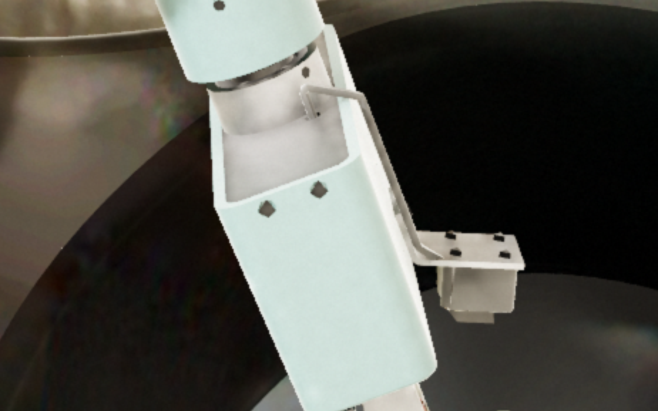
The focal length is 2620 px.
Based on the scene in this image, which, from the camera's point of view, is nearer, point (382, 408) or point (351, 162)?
point (351, 162)

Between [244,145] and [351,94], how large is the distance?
37 mm

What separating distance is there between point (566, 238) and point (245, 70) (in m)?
0.458

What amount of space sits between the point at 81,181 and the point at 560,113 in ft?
0.717

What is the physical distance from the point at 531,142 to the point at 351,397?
0.422 meters

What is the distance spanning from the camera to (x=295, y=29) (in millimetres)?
805

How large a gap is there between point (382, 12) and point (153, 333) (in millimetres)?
175

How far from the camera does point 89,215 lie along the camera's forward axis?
110.9cm

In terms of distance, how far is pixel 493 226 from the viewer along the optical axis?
1231mm

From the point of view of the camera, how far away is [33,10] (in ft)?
3.997

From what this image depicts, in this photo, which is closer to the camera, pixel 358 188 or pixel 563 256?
pixel 358 188

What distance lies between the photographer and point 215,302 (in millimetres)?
1182

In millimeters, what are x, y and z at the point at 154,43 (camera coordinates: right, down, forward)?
(-76, -71, 1139)

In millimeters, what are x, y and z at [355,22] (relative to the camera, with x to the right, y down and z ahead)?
(11, -80, 1136)

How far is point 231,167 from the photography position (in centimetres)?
79.5

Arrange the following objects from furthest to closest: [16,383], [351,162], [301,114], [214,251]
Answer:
1. [214,251]
2. [16,383]
3. [301,114]
4. [351,162]

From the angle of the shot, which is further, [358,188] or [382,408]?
[382,408]

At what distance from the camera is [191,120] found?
112.3cm

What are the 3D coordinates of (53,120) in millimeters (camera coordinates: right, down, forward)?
(-119, -37, 1128)

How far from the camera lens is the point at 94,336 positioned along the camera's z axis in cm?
112.7

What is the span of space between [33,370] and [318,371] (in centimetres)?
34.0

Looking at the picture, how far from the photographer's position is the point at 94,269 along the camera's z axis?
3.639 ft

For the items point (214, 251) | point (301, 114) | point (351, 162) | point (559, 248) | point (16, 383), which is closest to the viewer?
point (351, 162)
